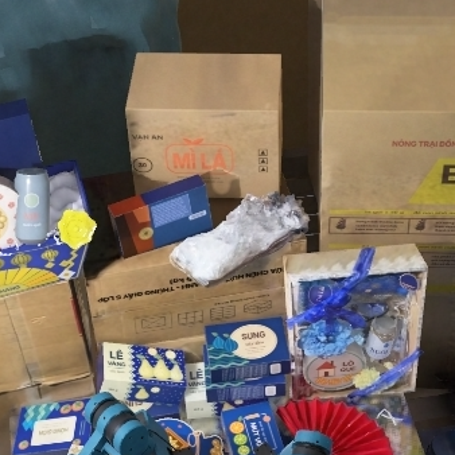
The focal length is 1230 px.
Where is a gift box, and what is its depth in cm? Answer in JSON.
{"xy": [377, 319], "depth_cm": 235.4}
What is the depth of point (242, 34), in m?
3.195
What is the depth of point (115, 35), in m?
2.399
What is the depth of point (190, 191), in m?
2.241
